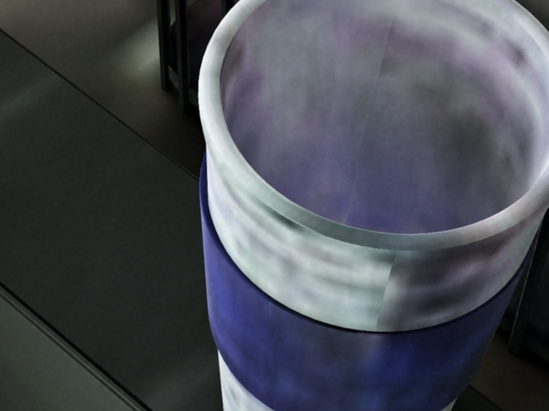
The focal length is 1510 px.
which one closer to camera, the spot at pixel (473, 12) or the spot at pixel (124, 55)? spot at pixel (473, 12)
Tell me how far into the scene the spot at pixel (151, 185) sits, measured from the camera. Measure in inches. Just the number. 20.9
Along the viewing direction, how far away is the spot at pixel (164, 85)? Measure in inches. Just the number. 21.8
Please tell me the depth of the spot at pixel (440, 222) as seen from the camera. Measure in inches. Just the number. 17.2
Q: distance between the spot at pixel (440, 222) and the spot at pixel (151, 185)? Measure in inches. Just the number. 5.2
